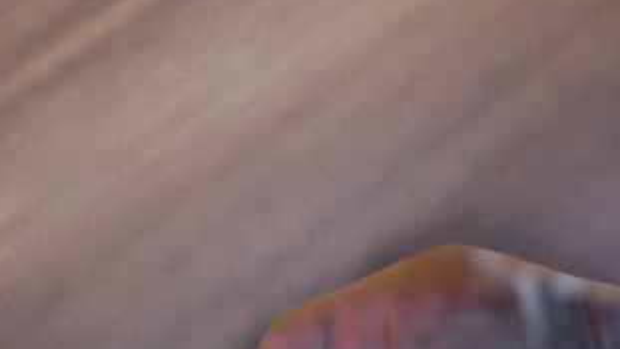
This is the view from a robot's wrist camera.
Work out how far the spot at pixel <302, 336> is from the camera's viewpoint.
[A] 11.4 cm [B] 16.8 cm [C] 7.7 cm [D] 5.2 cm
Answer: [C] 7.7 cm
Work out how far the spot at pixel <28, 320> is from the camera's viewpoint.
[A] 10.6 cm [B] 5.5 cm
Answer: [A] 10.6 cm
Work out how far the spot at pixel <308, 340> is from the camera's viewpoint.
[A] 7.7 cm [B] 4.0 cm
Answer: [A] 7.7 cm
